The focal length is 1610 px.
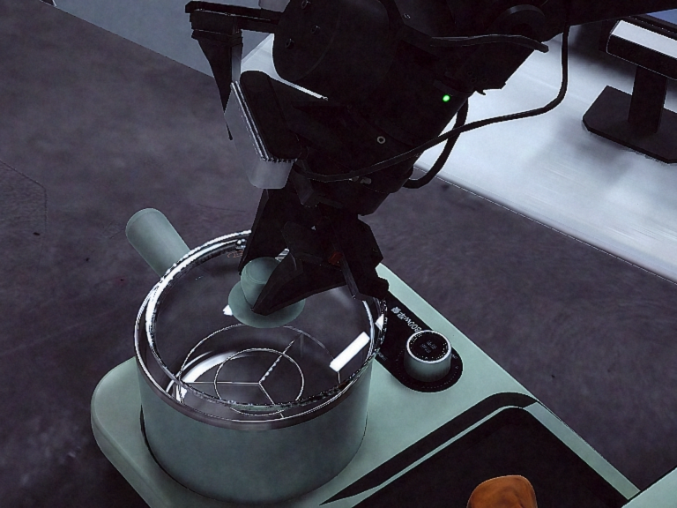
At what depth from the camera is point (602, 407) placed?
1.200 meters

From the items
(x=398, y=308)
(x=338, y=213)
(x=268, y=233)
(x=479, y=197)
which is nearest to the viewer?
(x=338, y=213)

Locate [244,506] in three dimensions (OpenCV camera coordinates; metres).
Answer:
(-0.062, 0.166, 1.057)

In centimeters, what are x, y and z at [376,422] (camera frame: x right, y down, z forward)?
(2.6, 11.6, 111.1)

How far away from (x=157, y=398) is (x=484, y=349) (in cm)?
31.4

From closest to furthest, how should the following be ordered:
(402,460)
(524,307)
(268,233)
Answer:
(268,233) < (402,460) < (524,307)

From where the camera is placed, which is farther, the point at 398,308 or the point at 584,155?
the point at 584,155

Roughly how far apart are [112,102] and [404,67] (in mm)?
593

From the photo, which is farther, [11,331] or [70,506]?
[11,331]

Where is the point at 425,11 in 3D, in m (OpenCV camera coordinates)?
(0.049, -0.136, 0.903)

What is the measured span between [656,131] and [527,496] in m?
0.493

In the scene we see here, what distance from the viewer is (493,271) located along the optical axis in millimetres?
1299

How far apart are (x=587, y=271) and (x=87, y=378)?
40.9cm

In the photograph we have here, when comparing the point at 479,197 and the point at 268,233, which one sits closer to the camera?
the point at 268,233

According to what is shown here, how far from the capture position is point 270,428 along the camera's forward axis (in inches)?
39.43

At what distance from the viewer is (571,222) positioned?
1337 mm

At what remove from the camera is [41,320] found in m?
1.246

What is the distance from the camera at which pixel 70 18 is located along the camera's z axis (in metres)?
1.520

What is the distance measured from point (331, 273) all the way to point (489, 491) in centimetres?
17.3

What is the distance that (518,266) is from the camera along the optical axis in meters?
1.303

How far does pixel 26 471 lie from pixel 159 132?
37.7 cm

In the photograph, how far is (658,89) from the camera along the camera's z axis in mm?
1371

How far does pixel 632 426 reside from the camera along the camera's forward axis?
1.189 meters
